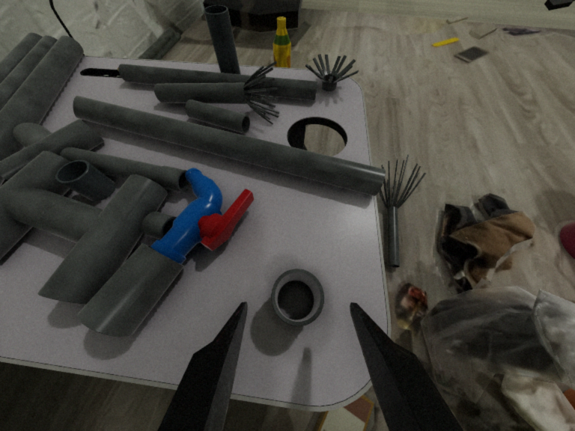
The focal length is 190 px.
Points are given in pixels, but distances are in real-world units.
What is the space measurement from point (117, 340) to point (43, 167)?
0.17 metres

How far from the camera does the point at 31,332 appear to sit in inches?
5.37

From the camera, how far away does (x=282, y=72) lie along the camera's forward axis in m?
0.30

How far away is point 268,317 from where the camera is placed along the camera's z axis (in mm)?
141

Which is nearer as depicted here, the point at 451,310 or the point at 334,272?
the point at 334,272

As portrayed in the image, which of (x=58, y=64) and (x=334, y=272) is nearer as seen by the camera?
(x=334, y=272)

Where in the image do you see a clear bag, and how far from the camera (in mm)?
(456,329), 279 mm

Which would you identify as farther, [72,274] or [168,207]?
[168,207]

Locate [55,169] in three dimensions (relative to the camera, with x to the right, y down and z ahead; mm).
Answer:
(-216, -43, 175)

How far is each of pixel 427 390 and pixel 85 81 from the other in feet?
1.62

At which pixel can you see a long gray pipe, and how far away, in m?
(300,162), 0.181 m

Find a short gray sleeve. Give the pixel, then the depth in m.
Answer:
(319,289), 0.118 m

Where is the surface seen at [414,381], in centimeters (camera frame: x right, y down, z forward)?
(4.2, 5.4, 6.2)

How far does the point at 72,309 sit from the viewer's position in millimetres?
143

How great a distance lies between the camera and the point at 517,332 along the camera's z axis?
0.23 metres

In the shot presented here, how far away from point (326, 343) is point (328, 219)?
9.8cm

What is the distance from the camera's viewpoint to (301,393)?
121 mm

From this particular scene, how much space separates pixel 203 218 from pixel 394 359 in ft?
0.47

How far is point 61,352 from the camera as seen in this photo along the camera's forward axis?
0.430 ft

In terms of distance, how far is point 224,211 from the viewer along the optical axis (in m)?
0.18
